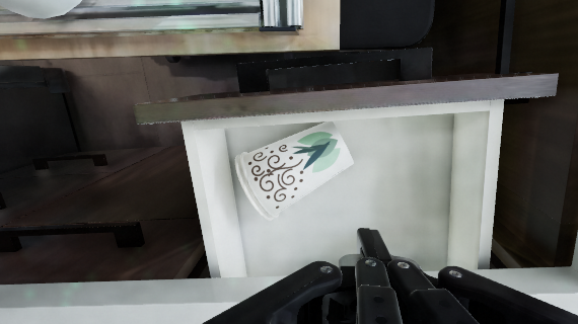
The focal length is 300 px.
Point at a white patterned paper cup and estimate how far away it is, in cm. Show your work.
Pixel: (295, 171)
Edges: (245, 192), (344, 142)
Size in pixels = √((344 - 245)² + (192 - 142)²) = 111 px
Physical size ≈ 12.1 cm
Depth = focal length × physical size / size in pixels = 300 × 12.1 / 111 = 32.7 cm
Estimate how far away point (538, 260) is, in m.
0.319
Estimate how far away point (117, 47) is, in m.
0.350
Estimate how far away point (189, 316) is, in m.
0.291
